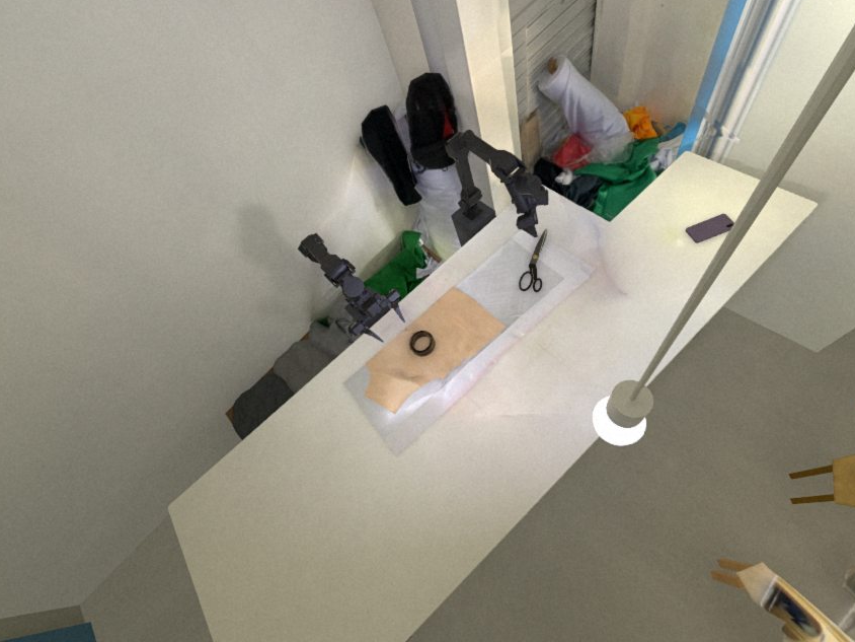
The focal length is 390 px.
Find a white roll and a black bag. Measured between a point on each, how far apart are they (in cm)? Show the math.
White roll: at (562, 85), depth ≈ 222.2 cm
Black bag: at (429, 100), depth ≈ 182.2 cm
Offset in the image plane ≈ 81.3 cm
Depth offset = 222.2 − 182.2 = 40.0 cm
Straight-line distance = √(offset in the image plane² + depth offset²) = √(81.3² + 40.0²) = 90.6 cm
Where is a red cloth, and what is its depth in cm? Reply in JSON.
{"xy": [568, 147], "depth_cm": 257.0}
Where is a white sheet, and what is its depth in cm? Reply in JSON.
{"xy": [490, 279], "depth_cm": 151.6}
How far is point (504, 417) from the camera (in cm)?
126.5
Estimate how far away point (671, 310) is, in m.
1.293
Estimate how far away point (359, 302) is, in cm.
115.0
